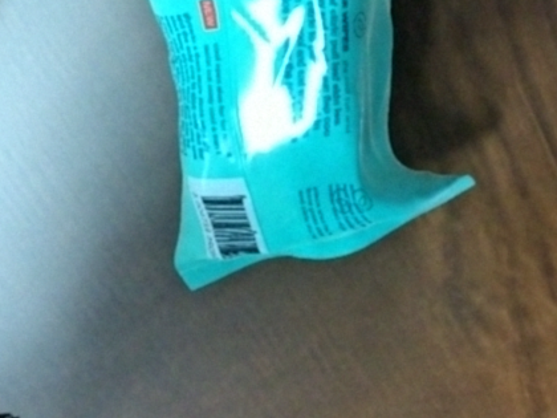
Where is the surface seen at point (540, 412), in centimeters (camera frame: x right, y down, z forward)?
(9.3, 7.2, 27.0)

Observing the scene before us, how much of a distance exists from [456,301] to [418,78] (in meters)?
0.079

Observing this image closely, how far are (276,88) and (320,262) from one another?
0.087 meters

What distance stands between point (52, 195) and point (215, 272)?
53 mm

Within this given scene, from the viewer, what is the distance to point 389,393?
0.267 metres

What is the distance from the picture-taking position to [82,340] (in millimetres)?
257

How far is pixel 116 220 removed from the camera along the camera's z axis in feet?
0.774

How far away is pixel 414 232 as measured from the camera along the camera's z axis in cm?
23.6

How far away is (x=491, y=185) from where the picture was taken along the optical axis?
22.7 centimetres

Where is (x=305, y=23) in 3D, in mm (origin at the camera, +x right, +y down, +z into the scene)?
(6, -39, 159)

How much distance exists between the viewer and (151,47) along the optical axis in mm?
209

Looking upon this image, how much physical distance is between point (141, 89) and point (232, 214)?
50mm

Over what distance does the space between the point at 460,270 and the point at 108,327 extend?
114 mm

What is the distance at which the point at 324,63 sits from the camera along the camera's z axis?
0.161 metres

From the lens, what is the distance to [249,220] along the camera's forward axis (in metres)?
0.191

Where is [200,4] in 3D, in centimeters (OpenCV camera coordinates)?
(-1.7, -4.4, 16.5)

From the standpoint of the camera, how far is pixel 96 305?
0.251 metres

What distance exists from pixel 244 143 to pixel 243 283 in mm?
80
